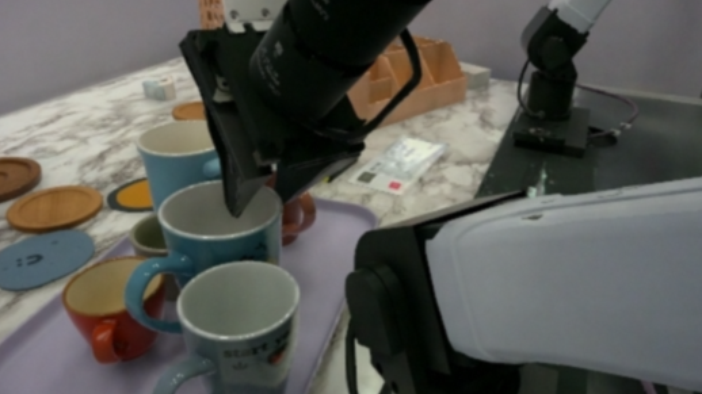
Question: What's the distance to the small white blue block seen at x=157, y=88 from the camera position? Reply in plain English.
Answer: From the viewpoint of this photo, the small white blue block seen at x=157, y=88 is 84.4 centimeters away.

Question: the light brown coaster seen at x=30, y=213 vs the cup seen at x=226, y=331, which is further away
Reply in plain English.
Answer: Between the cup seen at x=226, y=331 and the light brown coaster seen at x=30, y=213, the one that lies farther from the camera is the light brown coaster.

Question: From the camera, how far is the white package seen at x=388, y=164? Reply in plain English.
Answer: The depth of the white package seen at x=388, y=164 is 65.8 centimeters.

Question: How far off is point x=605, y=71 from whoever took this picture? Reply in plain English.
Answer: In camera coordinates, point x=605, y=71 has a depth of 101.8 centimeters.

Question: When you look at this photo, can you tell me which of the two, the blue coaster seen at x=41, y=257 or point x=405, y=294, is positioned farther away from the camera that took it? Reply in plain English.
Answer: From the camera's viewpoint, the farther of the blue coaster seen at x=41, y=257 and point x=405, y=294 is the blue coaster seen at x=41, y=257.

Question: Camera-to-point x=297, y=118 range? Reply in plain English.
Answer: The camera is separated from point x=297, y=118 by 29.8 centimeters.

Question: Is it point x=423, y=77 or point x=304, y=53 that's farther from the camera? Reply in plain English.
Answer: Ranking point x=423, y=77 and point x=304, y=53 by depth, the farther comes out as point x=423, y=77.

